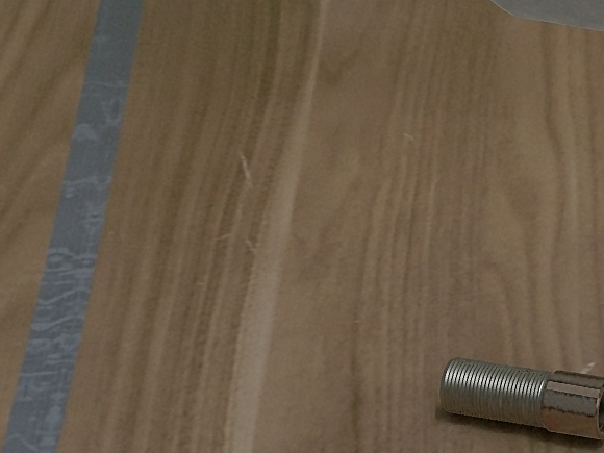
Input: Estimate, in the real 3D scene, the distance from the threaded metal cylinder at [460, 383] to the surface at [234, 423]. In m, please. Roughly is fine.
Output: 0.1m.
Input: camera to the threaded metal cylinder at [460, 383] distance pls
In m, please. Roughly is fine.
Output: 1.4m.
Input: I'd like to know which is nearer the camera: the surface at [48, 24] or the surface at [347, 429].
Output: The surface at [347, 429].
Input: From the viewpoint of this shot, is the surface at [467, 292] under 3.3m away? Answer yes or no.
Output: Yes.
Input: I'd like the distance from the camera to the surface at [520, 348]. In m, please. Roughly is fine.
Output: 1.4m.
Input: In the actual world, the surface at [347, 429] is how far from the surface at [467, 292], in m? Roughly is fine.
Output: 0.1m.
